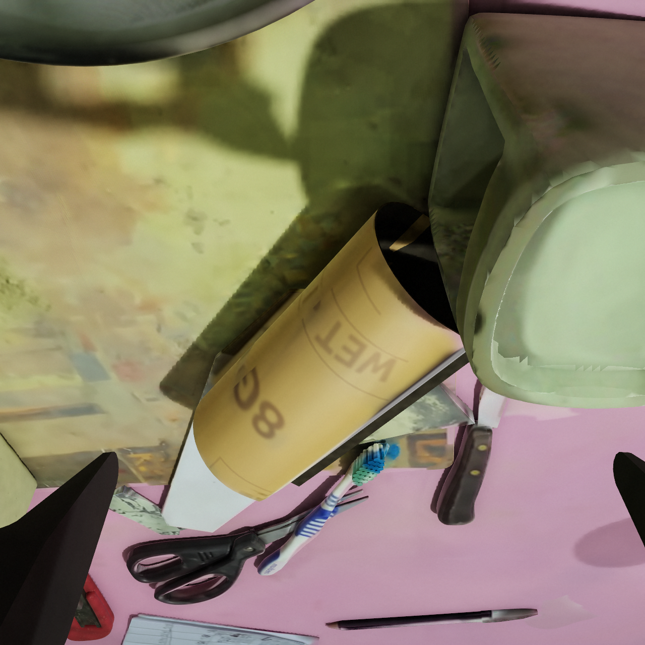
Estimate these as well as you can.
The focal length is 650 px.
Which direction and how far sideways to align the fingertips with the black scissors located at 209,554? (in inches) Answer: left: 3.4 in
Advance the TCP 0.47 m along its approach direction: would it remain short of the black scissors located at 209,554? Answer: nope
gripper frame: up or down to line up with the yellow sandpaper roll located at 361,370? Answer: down
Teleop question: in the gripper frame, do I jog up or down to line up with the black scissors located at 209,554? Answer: down
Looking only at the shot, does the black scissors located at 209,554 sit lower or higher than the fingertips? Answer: lower
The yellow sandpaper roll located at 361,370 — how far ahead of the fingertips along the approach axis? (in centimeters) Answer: 7.8 cm
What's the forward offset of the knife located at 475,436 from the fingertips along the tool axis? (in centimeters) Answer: 16.3 cm
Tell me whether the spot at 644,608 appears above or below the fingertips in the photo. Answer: below
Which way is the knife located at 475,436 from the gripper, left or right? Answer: right
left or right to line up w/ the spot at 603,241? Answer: right
